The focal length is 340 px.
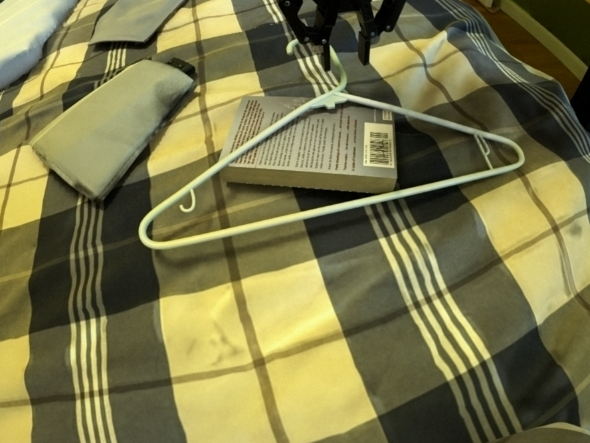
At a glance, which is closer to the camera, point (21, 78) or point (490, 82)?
point (490, 82)

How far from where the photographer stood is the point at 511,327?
24.4 centimetres

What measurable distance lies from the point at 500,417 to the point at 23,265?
49.8 centimetres

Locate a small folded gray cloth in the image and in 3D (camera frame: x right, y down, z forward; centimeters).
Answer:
(92, 140), at (-24.0, -9.2, 34.9)

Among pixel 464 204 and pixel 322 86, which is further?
pixel 322 86

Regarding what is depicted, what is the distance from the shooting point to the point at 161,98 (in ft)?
1.277

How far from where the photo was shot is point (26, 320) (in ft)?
0.926

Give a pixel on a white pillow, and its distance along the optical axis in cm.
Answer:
(3, 36), 49.3 cm

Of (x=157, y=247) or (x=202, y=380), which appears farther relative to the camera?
(x=157, y=247)

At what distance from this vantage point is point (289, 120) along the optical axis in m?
0.336

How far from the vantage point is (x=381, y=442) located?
0.221m

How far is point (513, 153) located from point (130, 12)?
0.737m

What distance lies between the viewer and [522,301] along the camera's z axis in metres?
0.253

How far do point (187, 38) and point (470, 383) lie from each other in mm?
630

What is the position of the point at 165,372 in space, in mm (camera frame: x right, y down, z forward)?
(-107, 126, 252)

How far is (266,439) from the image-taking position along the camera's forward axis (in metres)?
0.228

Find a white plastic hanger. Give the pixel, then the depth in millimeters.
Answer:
(327, 100), 343 millimeters

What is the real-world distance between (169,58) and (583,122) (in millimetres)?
1039

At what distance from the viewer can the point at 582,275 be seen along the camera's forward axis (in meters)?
0.267

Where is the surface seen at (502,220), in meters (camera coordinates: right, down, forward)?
(0.207, 0.003, 0.300)
